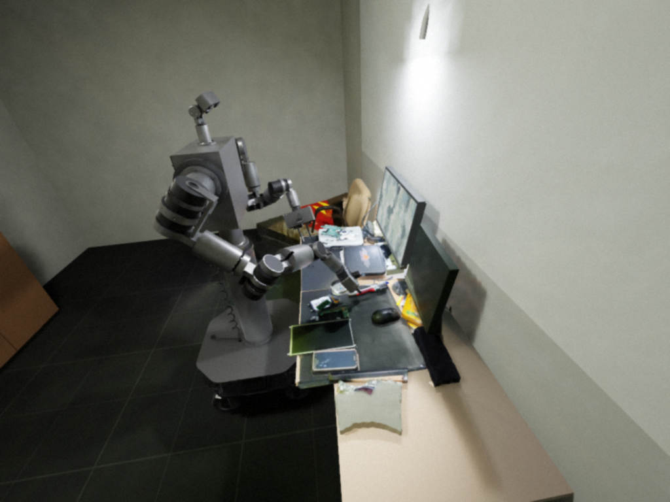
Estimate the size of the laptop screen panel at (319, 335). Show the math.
Real size ≈ 23.9 cm
Edges: (289, 340), (351, 331)
Size in pixels = √((351 - 289)² + (340 - 331)²) = 63 px
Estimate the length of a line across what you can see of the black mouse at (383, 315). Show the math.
Real size ≈ 11.7 cm
Edges: (371, 319), (399, 312)
Size in pixels = √((399 - 371)² + (319 - 312)²) = 29 px
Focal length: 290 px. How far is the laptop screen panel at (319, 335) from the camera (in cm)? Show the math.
Depth = focal length · real size / size in pixels = 290 · 23.9 / 63 = 110.0 cm
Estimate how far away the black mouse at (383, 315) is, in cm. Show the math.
Depth = focal length · real size / size in pixels = 290 · 11.7 / 29 = 117.0 cm
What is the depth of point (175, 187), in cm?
74.9
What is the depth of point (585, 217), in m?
0.56
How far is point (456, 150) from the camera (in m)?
0.99
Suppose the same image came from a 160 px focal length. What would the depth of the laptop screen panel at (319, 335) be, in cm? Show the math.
Depth = focal length · real size / size in pixels = 160 · 23.9 / 63 = 60.7 cm
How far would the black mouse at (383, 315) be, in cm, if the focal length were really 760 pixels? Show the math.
Depth = focal length · real size / size in pixels = 760 · 11.7 / 29 = 306.6 cm
